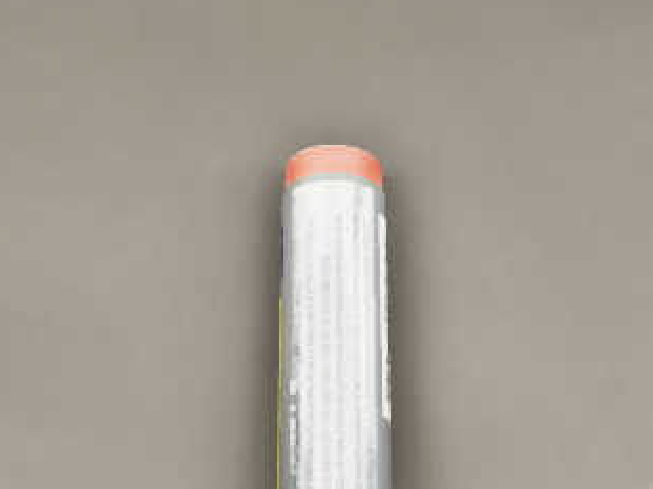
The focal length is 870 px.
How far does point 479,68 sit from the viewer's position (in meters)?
0.171

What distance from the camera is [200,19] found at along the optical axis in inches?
6.93

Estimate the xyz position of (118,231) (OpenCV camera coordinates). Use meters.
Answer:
(-0.037, -0.002, 0.158)

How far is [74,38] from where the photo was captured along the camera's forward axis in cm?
17.4

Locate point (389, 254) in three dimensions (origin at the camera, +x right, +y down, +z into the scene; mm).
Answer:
(11, 2, 156)

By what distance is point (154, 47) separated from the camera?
0.174 m

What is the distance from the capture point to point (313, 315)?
0.133 meters

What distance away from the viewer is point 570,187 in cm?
16.1

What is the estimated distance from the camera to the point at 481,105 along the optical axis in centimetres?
16.8

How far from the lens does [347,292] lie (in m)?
0.134

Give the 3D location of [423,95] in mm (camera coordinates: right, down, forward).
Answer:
(19, -27, 169)

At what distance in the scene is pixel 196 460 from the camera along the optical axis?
0.464 ft
